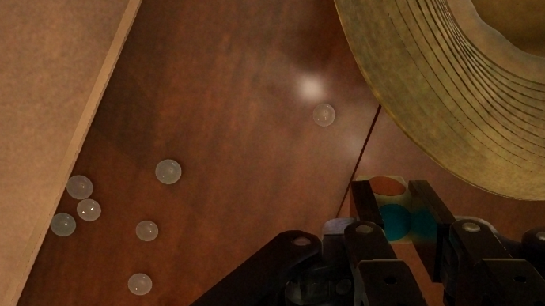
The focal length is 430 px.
In the gripper's forward direction, the gap from the tips to the glass pebble at [65, 224] measures 150 millimeters.
I need to move sideways to line up with the glass pebble at [65, 224], and the move is 220 millimeters left.
